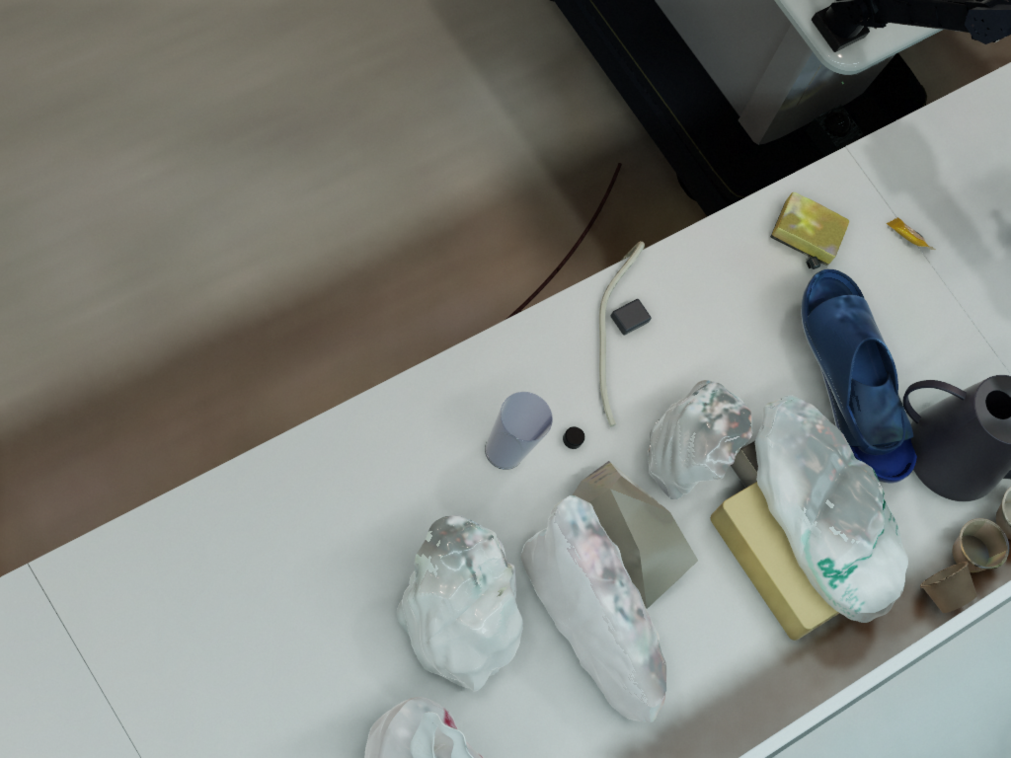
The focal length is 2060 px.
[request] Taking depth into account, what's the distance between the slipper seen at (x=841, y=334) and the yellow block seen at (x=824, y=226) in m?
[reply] about 0.22 m
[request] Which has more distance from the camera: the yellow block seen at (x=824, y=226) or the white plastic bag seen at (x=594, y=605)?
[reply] the yellow block
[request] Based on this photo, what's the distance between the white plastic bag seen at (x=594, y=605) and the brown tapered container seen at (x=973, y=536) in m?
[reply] about 0.64 m
